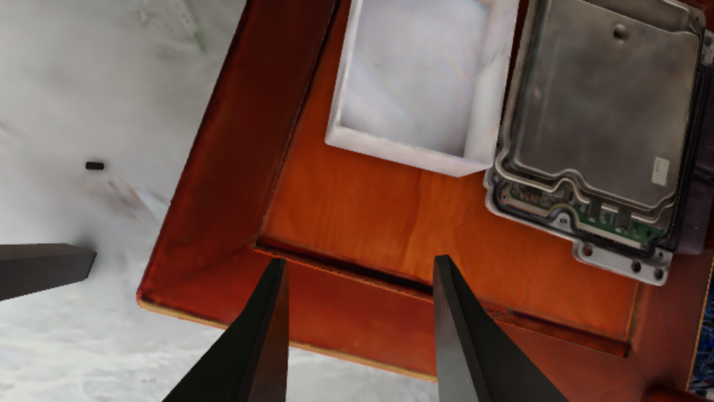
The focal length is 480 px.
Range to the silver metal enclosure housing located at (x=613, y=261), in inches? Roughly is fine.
13
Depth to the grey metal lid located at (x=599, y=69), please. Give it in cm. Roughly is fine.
35
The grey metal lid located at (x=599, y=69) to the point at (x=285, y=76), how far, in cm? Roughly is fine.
23
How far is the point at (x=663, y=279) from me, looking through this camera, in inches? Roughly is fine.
14
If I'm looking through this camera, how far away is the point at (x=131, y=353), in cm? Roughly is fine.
69
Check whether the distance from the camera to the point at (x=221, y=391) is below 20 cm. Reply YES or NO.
YES
